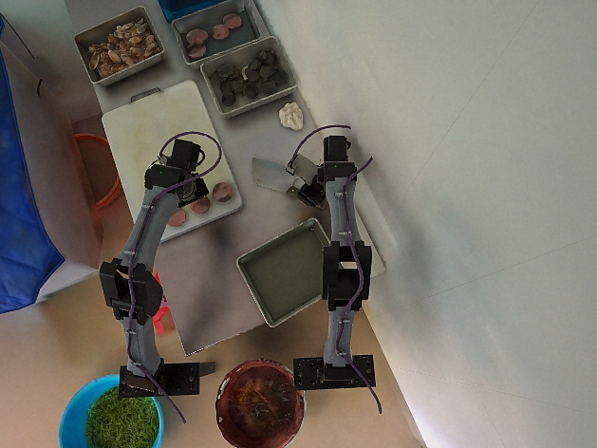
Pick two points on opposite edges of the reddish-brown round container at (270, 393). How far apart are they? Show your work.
Real size ≈ 31.5 cm
Opposite edges: (215, 406), (306, 406)
Size in pixels = 306 - 215 = 91 px
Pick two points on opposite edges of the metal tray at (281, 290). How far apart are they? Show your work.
Real size ≈ 20.5 cm
Opposite edges: (274, 237), (310, 304)
Size in pixels = sqrt((310 - 274)^2 + (304 - 237)^2) = 76 px
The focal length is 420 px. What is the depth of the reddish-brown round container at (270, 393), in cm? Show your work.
Depth = focal length * real size / size in pixels = 420 * 31.5 / 91 = 145.4 cm
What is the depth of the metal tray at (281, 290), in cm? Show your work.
Depth = focal length * real size / size in pixels = 420 * 20.5 / 76 = 113.3 cm
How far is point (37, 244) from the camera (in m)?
1.219
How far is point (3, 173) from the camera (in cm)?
127.3
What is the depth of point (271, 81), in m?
1.326
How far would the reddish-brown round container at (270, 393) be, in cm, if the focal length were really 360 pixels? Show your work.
Depth = focal length * real size / size in pixels = 360 * 31.5 / 91 = 124.6 cm
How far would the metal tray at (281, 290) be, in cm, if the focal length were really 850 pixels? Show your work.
Depth = focal length * real size / size in pixels = 850 * 20.5 / 76 = 229.3 cm
